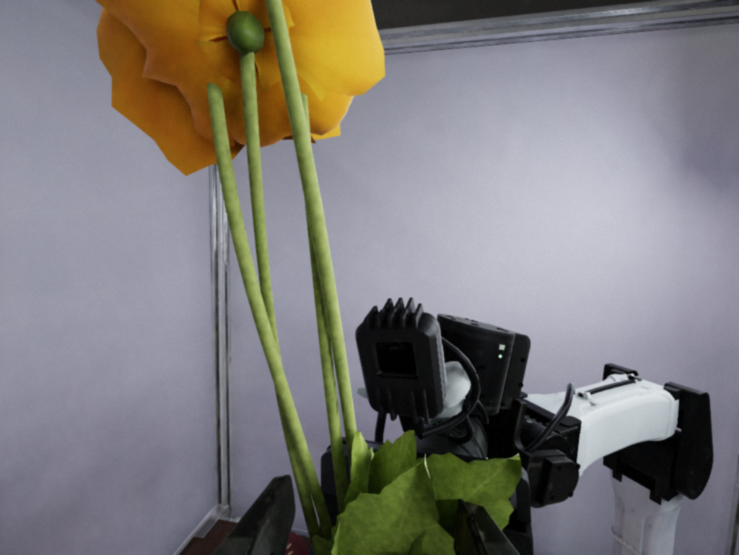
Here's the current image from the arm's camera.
Operator: How far away does the orange poppy spray at (284, 55) sit from the point where this was shot?
Robot: 2.3 inches, roughly.
Operator: Estimate the camera's range to the surface at (703, 110).
Robot: 21.8 inches or so.
Operator: If I'm looking through this camera, how far away is the surface at (379, 142)?
Robot: It's 26.2 inches away.
Operator: Is distance camera to the surface at (445, 446) smaller than 20 inches?
Robot: yes
Operator: Work out how far the surface at (617, 134) is from the camera's viewpoint.
Robot: About 22.9 inches from the camera.
Operator: Give me the range from the camera to the surface at (97, 480).
Robot: 19.8 inches.
Operator: how far is the surface at (143, 262) from the orange poppy spray at (284, 55) in real life
Robot: It's about 24.8 inches.
Operator: Could you estimate how far the surface at (143, 262) is from the camera?
Robot: Its depth is about 22.3 inches.
